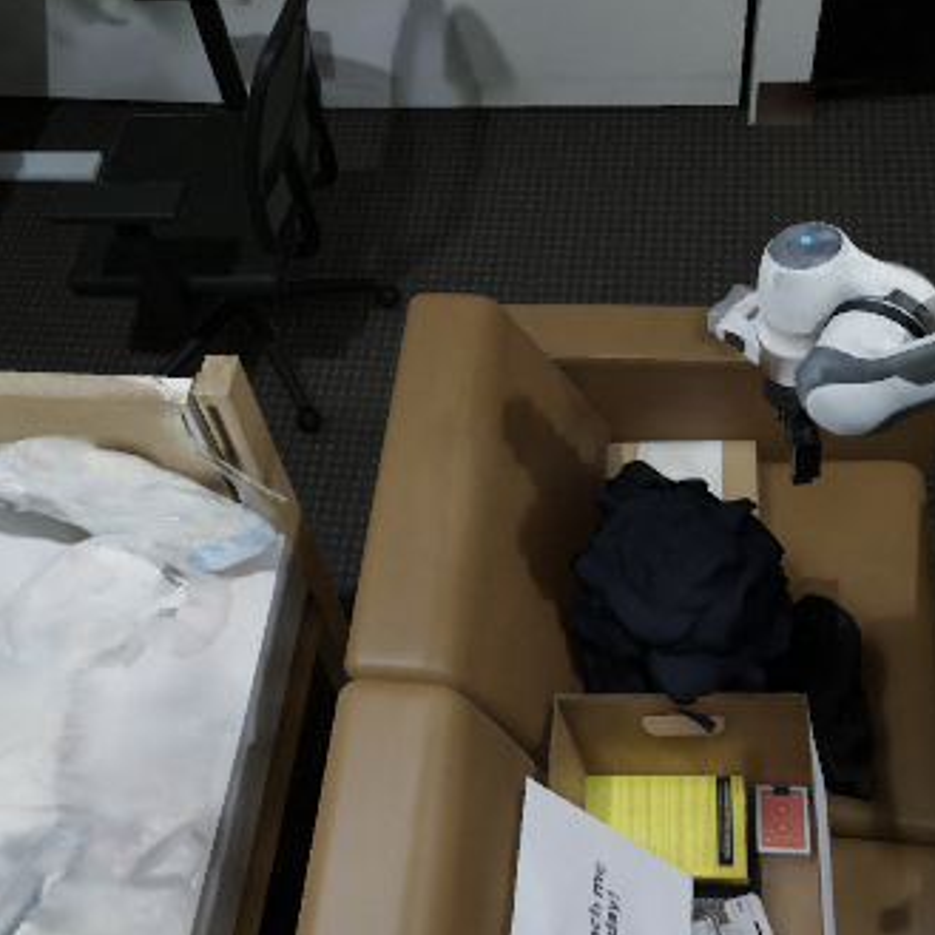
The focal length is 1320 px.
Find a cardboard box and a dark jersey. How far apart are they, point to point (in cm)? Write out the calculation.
Cardboard box: pixel (763, 757), depth ≈ 173.5 cm
Dark jersey: pixel (660, 566), depth ≈ 164.4 cm
Gap in the image plane ≈ 30.7 cm
Depth gap = 173.5 - 164.4 = 9.1 cm
Total distance = √(gap in the image plane² + depth gap²) = √(30.7² + 9.1²) = 32.0 cm
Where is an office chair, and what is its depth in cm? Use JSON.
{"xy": [234, 171], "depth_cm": 269.3}
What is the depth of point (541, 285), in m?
2.98
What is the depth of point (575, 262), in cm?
300.5
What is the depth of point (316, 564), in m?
2.10
